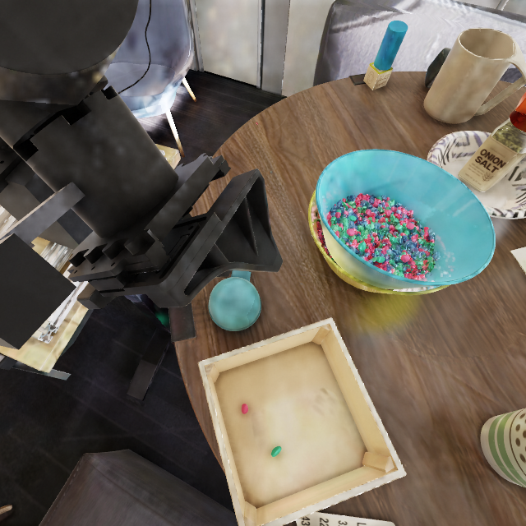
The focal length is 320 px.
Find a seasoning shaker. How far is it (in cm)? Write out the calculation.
Location: (496, 156)
Opposite edges: (485, 139), (513, 167)
Size in the image = √((513 - 485)² + (167 - 139)²) = 40 px
Real size ≈ 5.1 cm
Depth = focal length × real size / size in the image = 320 × 5.1 / 40 = 40.8 cm
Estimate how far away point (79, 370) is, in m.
1.342
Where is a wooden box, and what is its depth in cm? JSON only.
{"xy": [329, 431], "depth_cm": 30.5}
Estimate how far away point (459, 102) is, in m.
0.469
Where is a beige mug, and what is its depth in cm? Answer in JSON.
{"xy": [464, 98], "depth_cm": 46.2}
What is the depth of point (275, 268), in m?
0.234
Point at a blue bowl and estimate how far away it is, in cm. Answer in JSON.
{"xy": [407, 177], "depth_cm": 36.9}
